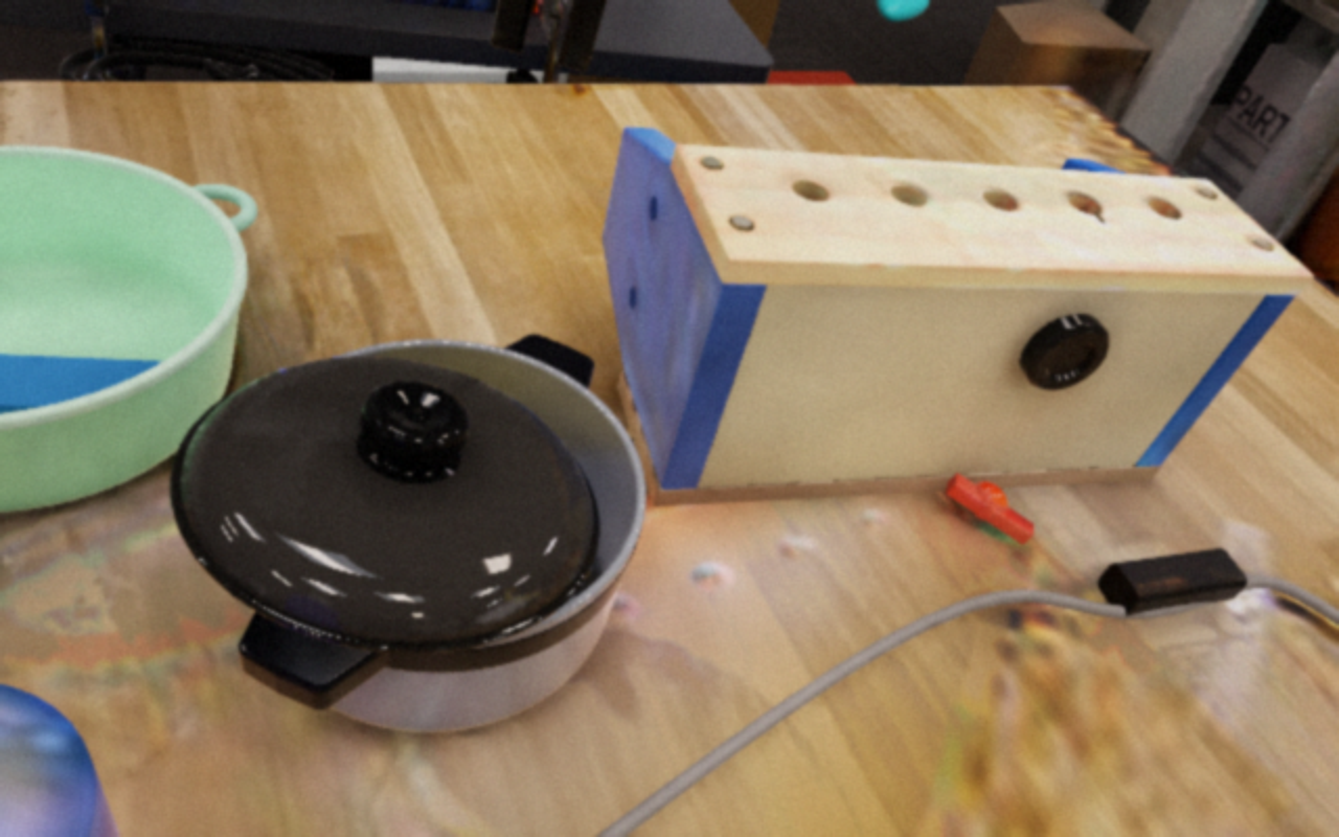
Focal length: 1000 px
[request] Which is nearer in depth, the black pot lid near (377, 476) or the grey cable?
[reply] black pot lid
[request] Not the length, the width: how wide is the black pot lid near (377, 476)? (Unit: mm)
[reply] 115
